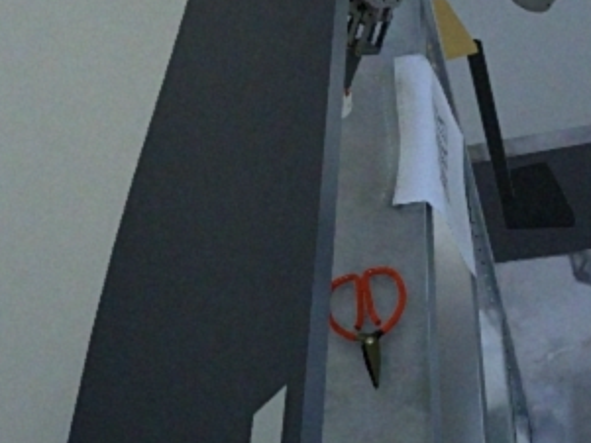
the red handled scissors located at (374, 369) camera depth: 40.6 inches
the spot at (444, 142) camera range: 53.1 inches
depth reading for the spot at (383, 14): 45.7 inches
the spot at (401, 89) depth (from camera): 52.8 inches
